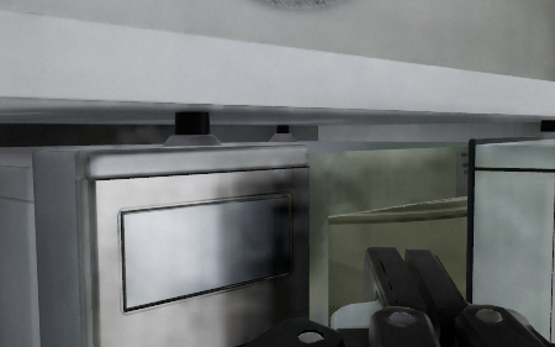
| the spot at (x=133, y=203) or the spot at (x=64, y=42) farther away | the spot at (x=133, y=203) |
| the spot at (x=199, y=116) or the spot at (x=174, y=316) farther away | the spot at (x=199, y=116) |
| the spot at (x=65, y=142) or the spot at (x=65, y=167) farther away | the spot at (x=65, y=142) |
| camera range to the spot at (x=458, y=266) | 60.0 cm |
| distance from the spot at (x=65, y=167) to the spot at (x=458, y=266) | 48.8 cm |
